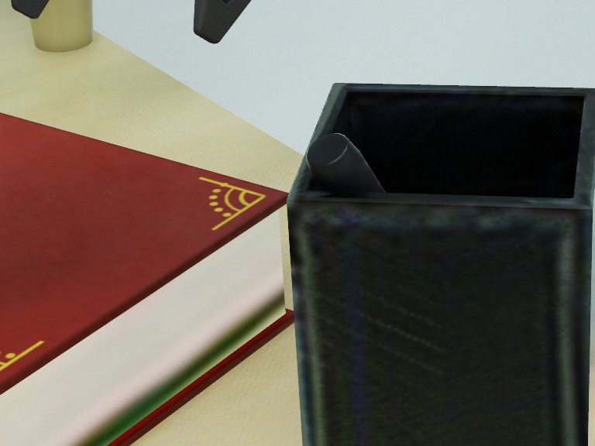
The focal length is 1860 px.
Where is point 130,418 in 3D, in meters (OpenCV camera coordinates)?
(-0.059, 0.070, 0.660)

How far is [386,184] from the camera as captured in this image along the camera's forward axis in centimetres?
63.3

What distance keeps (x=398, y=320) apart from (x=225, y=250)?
13.4 cm

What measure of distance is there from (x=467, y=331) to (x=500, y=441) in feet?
0.134

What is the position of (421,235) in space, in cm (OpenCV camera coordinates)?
(3.7, 0.4, 54.9)

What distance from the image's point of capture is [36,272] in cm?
65.9

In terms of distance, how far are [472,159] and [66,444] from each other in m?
0.169

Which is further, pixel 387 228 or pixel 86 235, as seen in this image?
pixel 86 235

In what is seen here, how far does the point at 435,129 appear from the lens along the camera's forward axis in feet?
2.035

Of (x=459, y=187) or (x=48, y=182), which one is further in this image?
(x=48, y=182)

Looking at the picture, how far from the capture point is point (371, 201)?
54.6cm

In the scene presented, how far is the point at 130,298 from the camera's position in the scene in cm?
63.8

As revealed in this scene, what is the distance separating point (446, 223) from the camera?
1.789ft

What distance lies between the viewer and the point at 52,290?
646mm

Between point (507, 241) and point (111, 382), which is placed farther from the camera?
point (111, 382)

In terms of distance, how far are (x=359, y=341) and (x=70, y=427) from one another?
0.120 metres

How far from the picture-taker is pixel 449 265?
55.2 centimetres
